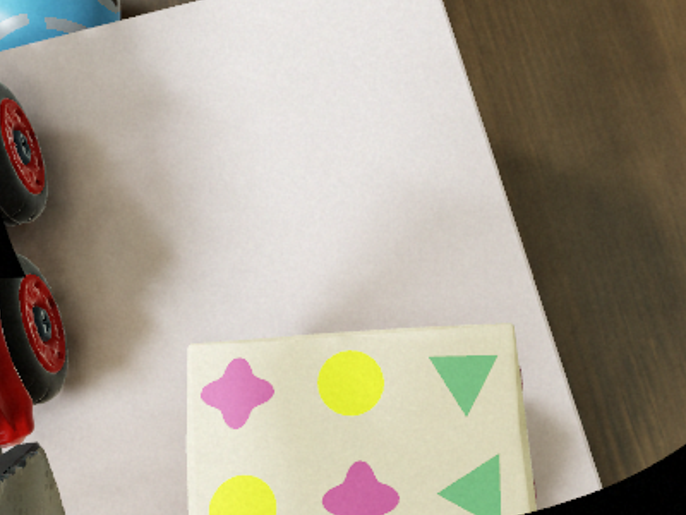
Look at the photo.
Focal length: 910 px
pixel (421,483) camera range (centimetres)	14.5
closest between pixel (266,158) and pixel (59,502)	pixel (59,502)
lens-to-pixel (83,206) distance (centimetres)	22.5
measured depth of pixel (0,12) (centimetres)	29.8
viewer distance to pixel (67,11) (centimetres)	30.5
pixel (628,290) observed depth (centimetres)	31.3
